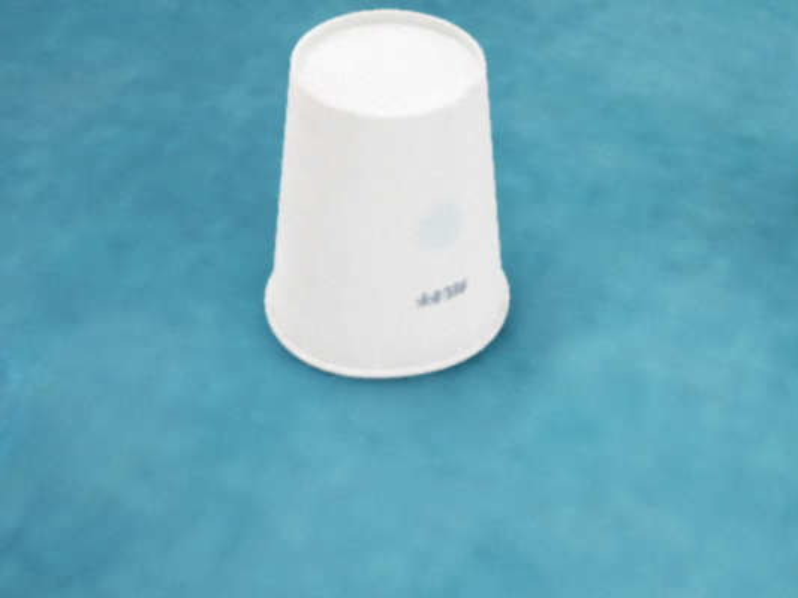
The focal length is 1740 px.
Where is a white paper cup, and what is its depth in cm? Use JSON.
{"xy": [394, 248], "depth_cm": 46.9}
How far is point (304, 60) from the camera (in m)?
0.471
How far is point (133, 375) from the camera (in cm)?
49.1
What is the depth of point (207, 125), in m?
0.583
